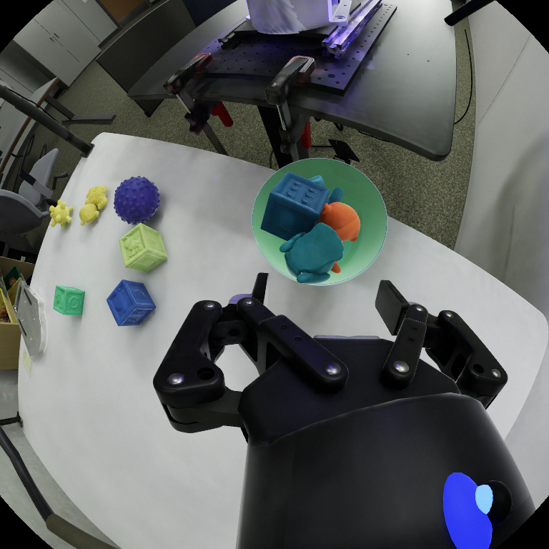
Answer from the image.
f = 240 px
| the blue block at pixel column 295, row 214 ↔ the teal toy at pixel column 317, row 249 distance (cm) | 4.6 |
| closest between the purple ball at pixel column 137, row 199 and the yellow toy at pixel column 86, row 216 | purple ball |
| depth to the light green block at pixel column 142, row 248 (cm) | 33.1 |
| less depth (the blue block at pixel column 295, row 214 vs the spot at pixel column 264, row 262) | blue block at pixel column 295, row 214 |
| estimated depth of the teal toy at pixel column 317, row 249 (cm) | 22.4 |
| spatial distance the spot at pixel column 279, row 530 to the light green block at pixel column 142, row 248 (cm) | 37.6 |
